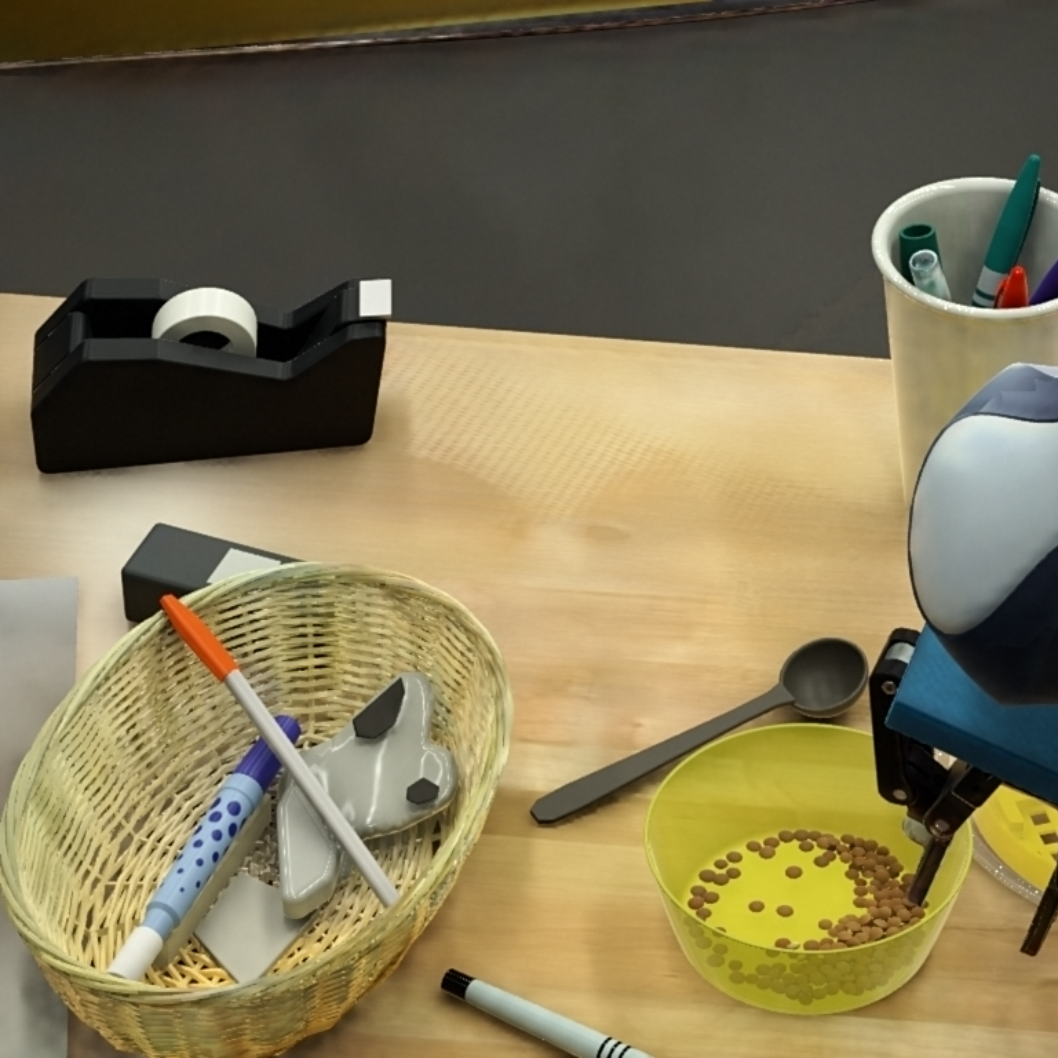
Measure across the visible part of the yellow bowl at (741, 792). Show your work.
Actual span ≈ 12.0 cm
Edges: (679, 764), (920, 968)
Span in the image = sqrt((920 - 679)^2 + (968 - 764)^2) = 316 px
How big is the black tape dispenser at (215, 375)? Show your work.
Actual span ≈ 14.4 cm
Edges: (32, 375), (381, 375)
Span in the image = 381 - 32 = 349 px
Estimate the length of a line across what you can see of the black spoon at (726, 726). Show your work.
Actual span ≈ 15.0 cm
Edges: (535, 822), (866, 657)
Span in the image = sqrt((866 - 535)^2 + (822 - 657)^2) = 370 px
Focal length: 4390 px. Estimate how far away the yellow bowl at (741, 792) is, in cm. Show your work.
Distance = focal length * actual span / span in the image = 4390 * 12.0 / 316 = 166.7 cm
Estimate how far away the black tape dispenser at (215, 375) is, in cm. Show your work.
Distance = focal length * actual span / span in the image = 4390 * 14.4 / 349 = 181.1 cm
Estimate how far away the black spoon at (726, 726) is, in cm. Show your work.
Distance = focal length * actual span / span in the image = 4390 * 15.0 / 370 = 178.0 cm
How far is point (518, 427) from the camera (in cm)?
184.9
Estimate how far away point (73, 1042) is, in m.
1.58
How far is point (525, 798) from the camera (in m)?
1.68
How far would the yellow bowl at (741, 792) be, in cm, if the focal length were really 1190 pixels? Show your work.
Distance = focal length * actual span / span in the image = 1190 * 12.0 / 316 = 45.2 cm
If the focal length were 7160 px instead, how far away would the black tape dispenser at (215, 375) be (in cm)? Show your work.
Distance = focal length * actual span / span in the image = 7160 * 14.4 / 349 = 295.4 cm
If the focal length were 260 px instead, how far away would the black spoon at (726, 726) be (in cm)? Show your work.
Distance = focal length * actual span / span in the image = 260 * 15.0 / 370 = 10.5 cm
